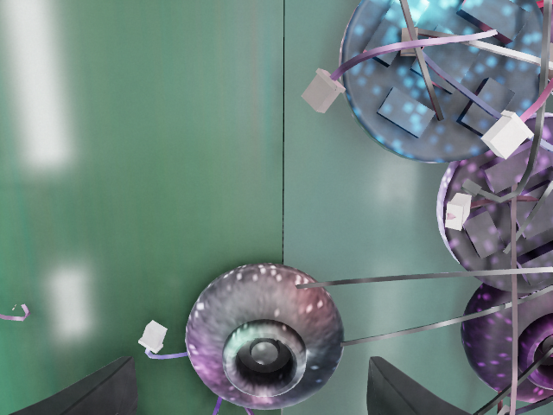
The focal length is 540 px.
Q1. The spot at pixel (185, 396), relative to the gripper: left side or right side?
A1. Left.

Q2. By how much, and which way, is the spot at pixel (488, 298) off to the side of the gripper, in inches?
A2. Approximately 2.4 in to the right.

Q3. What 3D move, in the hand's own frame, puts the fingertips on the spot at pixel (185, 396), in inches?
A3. The gripper should go 0.8 in to the left, 0.8 in down and 0.7 in forward.

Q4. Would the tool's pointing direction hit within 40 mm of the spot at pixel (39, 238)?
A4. no

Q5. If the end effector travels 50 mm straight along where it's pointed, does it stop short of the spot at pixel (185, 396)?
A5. no

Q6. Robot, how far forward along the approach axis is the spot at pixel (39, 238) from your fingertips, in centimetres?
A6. Roughly 1.8 cm.

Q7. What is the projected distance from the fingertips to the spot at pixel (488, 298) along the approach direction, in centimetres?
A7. Close to 0.8 cm.

